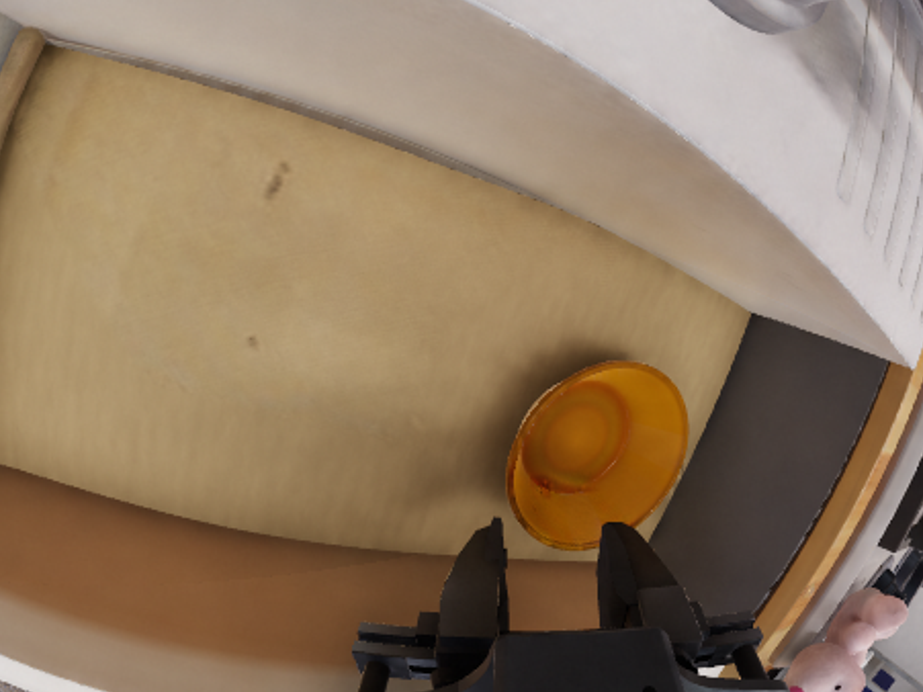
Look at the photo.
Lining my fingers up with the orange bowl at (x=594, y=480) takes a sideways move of 2.3 cm to the right.
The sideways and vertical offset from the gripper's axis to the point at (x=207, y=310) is 10.6 cm to the left and 7.4 cm up.
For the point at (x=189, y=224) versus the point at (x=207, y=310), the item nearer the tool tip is the point at (x=207, y=310).
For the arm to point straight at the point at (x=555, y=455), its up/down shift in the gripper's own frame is 0.2 cm up.
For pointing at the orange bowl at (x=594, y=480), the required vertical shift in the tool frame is down.
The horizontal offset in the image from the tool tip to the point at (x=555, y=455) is 0.5 cm to the right.
